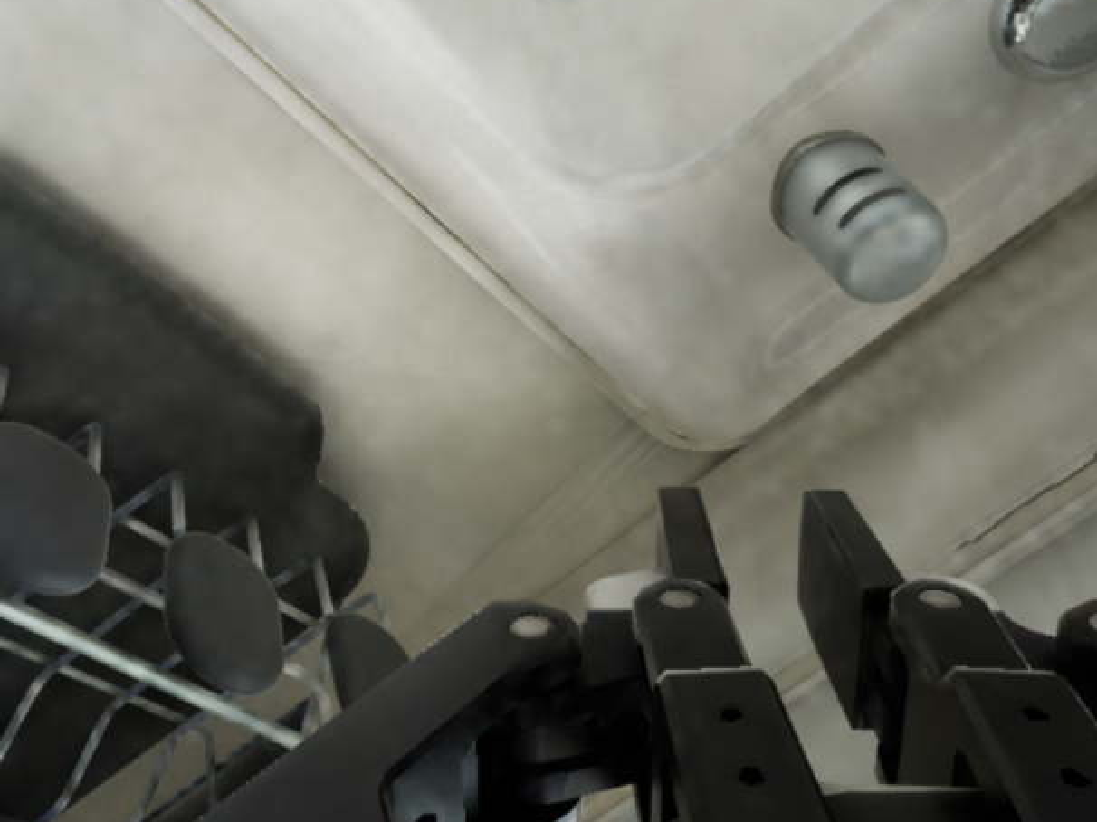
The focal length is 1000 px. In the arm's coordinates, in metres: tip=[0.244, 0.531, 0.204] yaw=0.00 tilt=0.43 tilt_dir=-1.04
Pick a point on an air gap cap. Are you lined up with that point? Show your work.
Air gap cap: pixel (895, 236)
Spot straight below the gripper: (499, 54)
Offset right in the image ≈ 0.111 m
Offset up in the image ≈ -0.033 m
Image right, in the arm's axes = (cos(yaw), sin(yaw)) = (cos(0.00), sin(0.00)) = (1.000, 0.000)
Image up, in the arm's axes = (-sin(yaw), cos(yaw)) = (0.000, 1.000)
Move = offset right * image right + offset up * image up = 0.111 * (1.000, 0.000) + (-0.033) * (0.000, 1.000) = (0.111, -0.033) m
New position = tip + move = (0.244, 0.531) + (0.111, -0.033) = (0.355, 0.498) m
Distance to move = sqrt(0.111^2 + (-0.033)^2) = 0.116 m
Lined up (within 0.02 m)? 0.116 >= 0.02, so no
